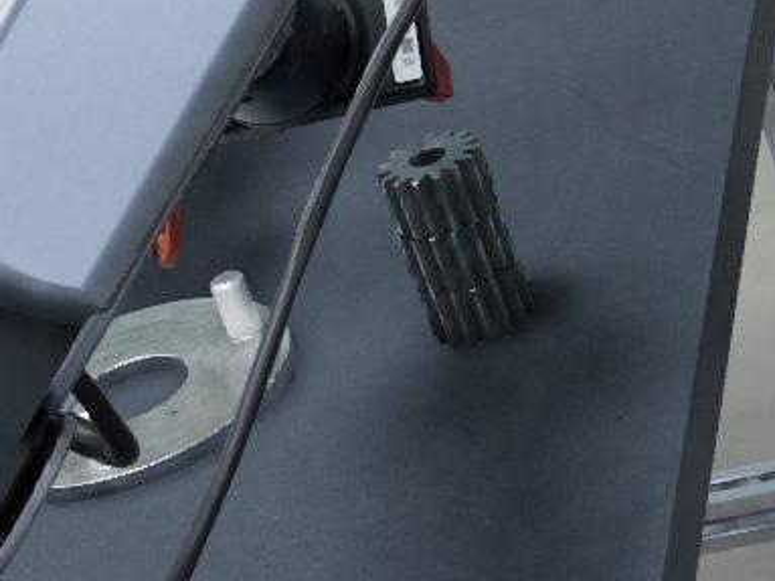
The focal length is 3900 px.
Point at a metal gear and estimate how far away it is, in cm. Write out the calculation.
Position in the image: (454, 314)
Edge pixels: (431, 327), (528, 283)
Size in pixels = sqrt((528 - 431)^2 + (327 - 283)^2) = 107 px
Physical size ≈ 4.2 cm
Distance = focal length * physical size / size in pixels = 3900 * 4.2 / 107 = 153.1 cm
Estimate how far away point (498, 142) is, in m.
1.71
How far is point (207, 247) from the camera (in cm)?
170.8
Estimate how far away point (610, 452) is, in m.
1.44
